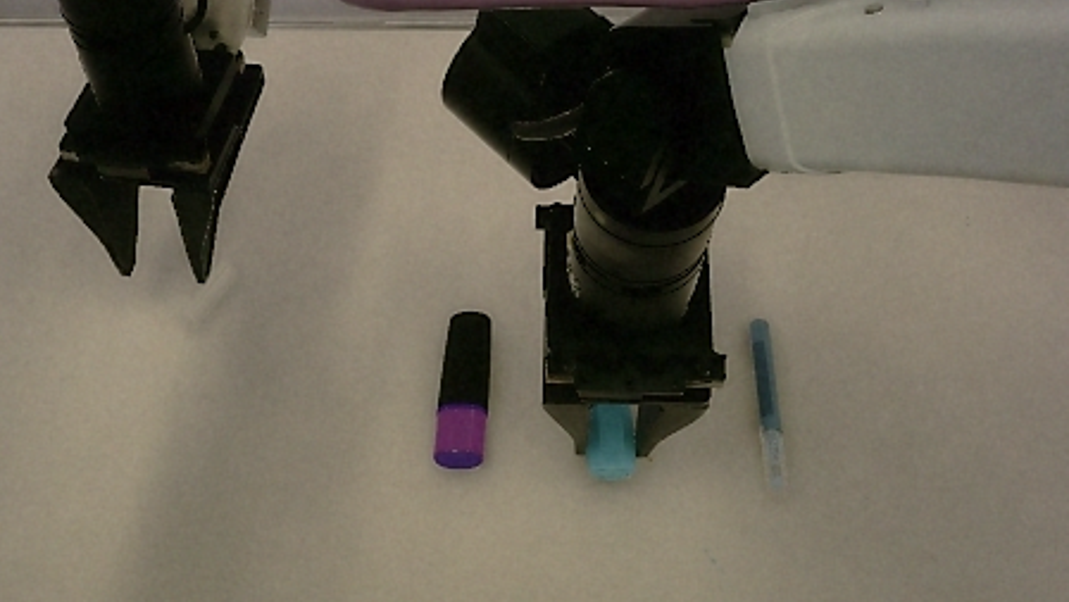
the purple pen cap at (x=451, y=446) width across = 26 mm.
